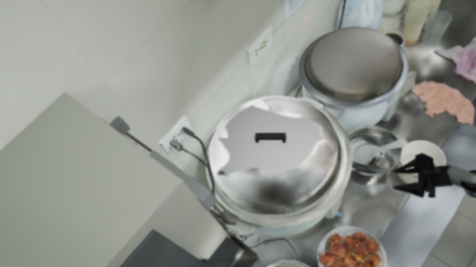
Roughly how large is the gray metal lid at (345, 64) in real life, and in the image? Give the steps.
Actual size ≈ 32.5 cm
Endpoints: (304, 64), (403, 64)
Size in the image = 403 - 304 = 99 px
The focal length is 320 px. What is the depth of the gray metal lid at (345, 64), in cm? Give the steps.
Depth = focal length * actual size / size in the image = 320 * 32.5 / 99 = 105.1 cm
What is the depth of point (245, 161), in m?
0.953
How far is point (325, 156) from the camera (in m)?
0.923
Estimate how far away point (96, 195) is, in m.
0.497
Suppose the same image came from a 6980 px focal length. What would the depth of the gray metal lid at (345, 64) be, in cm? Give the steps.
Depth = focal length * actual size / size in the image = 6980 * 32.5 / 99 = 2291.4 cm
